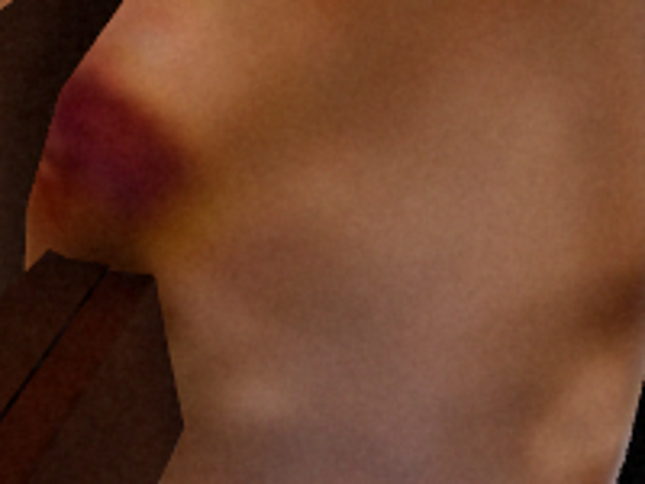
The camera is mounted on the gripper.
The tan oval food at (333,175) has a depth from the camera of 6.0 cm.
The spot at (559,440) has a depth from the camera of 7.2 cm.
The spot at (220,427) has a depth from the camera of 7.0 cm.
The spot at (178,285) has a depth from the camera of 6.5 cm.
